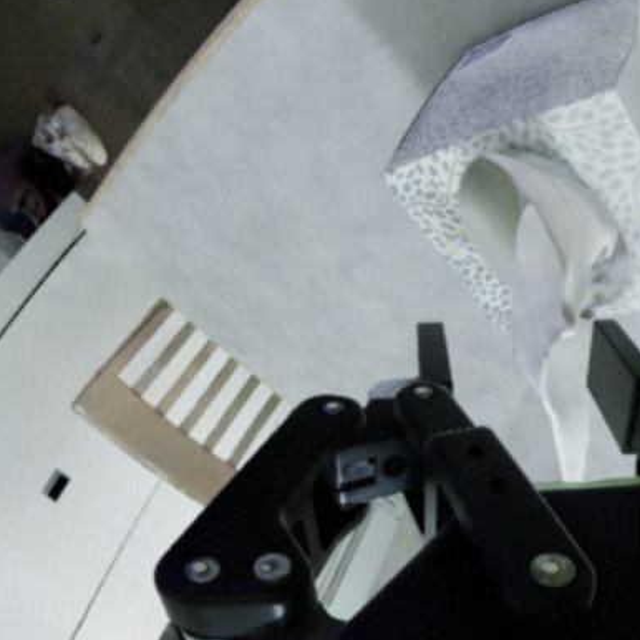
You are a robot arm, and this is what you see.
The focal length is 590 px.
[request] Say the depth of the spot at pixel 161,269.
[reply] 72.1 cm
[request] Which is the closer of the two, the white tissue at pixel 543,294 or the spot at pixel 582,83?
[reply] the white tissue at pixel 543,294
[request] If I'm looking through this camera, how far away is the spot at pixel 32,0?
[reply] 150.9 cm
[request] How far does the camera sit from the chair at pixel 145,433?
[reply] 108.5 cm
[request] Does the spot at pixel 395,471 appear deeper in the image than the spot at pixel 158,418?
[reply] no
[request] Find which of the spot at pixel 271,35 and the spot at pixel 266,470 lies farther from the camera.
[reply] the spot at pixel 271,35
